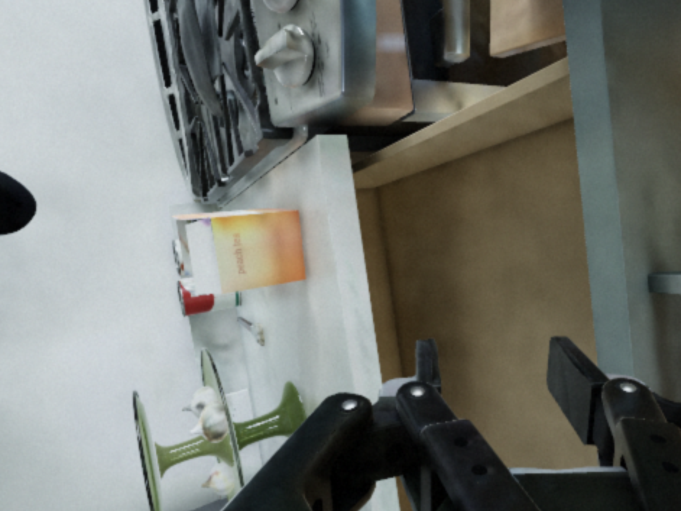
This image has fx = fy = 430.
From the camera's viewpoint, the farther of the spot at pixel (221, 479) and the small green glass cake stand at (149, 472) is the spot at pixel (221, 479).
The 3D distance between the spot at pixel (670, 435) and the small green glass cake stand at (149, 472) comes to 617mm.
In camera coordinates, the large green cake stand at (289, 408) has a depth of 679mm.
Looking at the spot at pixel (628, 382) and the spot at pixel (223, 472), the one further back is the spot at pixel (223, 472).
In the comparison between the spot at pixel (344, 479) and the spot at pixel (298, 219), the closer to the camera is the spot at pixel (344, 479).
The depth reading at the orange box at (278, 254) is 541mm.
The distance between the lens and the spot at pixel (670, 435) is 79mm.
